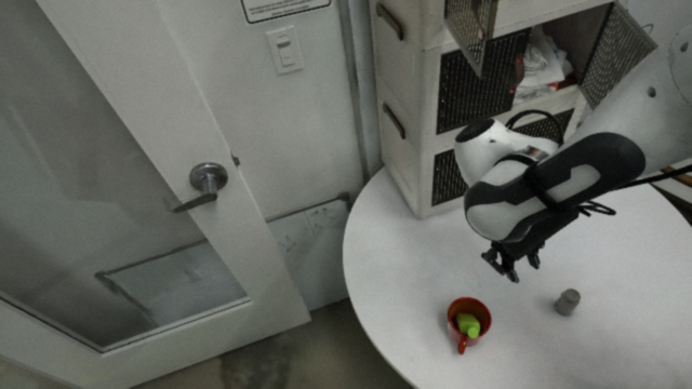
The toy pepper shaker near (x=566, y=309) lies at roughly 33.7 inches from the camera.
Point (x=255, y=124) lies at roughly 42.5 inches from the camera.
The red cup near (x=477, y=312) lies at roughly 34.4 inches from the camera.
